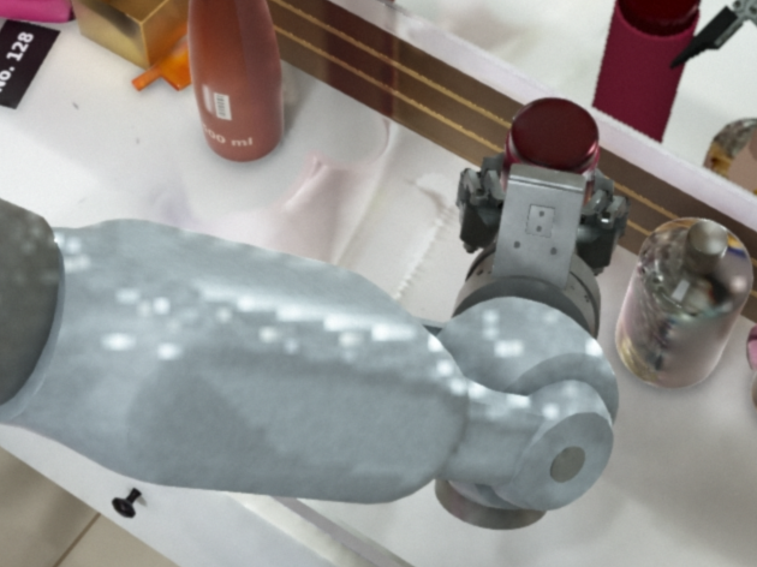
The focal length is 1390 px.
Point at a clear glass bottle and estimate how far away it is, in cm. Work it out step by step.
Pixel: (665, 339)
Endpoints: (629, 285), (736, 321)
Size in the image = sqrt((736 - 629)^2 + (321 - 285)^2) = 113 px
Physical size ≈ 7.8 cm
Distance = focal length * physical size / size in the image = 1390 * 7.8 / 113 = 95.9 cm
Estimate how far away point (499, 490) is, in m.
0.621
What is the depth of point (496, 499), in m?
0.633
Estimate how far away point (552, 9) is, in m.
0.936
